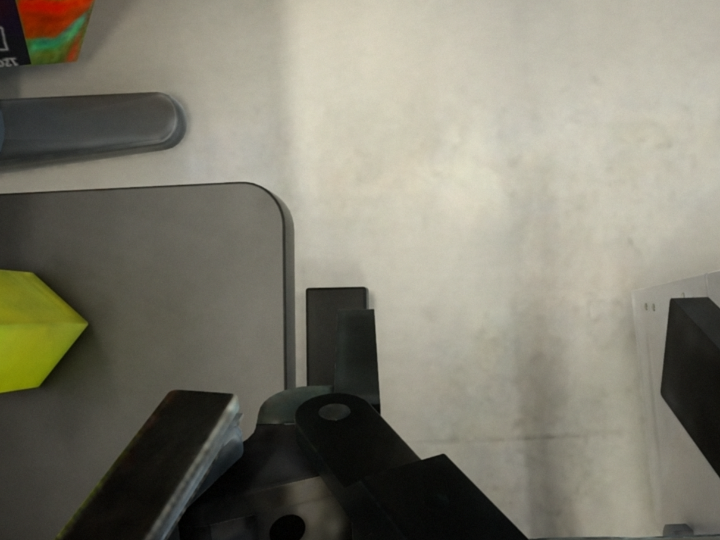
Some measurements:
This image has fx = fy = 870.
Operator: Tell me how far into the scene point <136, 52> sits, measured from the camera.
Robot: From the viewpoint of this photo, point <136, 52> is 107.6cm away.
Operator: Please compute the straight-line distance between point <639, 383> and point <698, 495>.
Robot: The vector from point <639, 383> to point <698, 495> has a length of 26.4cm.
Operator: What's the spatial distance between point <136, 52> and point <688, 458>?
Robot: From point <136, 52> to point <688, 458> it is 77.8cm.
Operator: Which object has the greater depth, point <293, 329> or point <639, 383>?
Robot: Comparing point <639, 383> and point <293, 329>, the more distant object is point <639, 383>.
